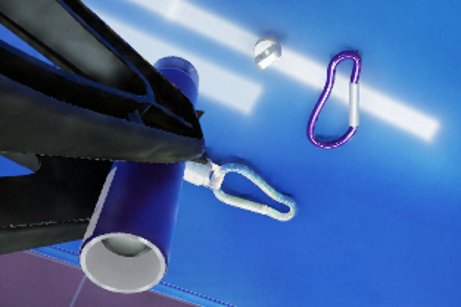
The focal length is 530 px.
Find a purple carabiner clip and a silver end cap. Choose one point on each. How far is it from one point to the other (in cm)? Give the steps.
Purple carabiner clip: at (352, 119), depth ≈ 22.6 cm
Silver end cap: at (267, 52), depth ≈ 20.6 cm
Difference in the image plane ≈ 4.5 cm
Depth difference = 22.6 - 20.6 = 2.0 cm
Straight-line distance = √(difference in the image plane² + depth difference²) = √(4.5² + 2.0²) = 4.9 cm
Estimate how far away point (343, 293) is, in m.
0.29
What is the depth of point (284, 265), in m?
0.28
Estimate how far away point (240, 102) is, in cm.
22.5
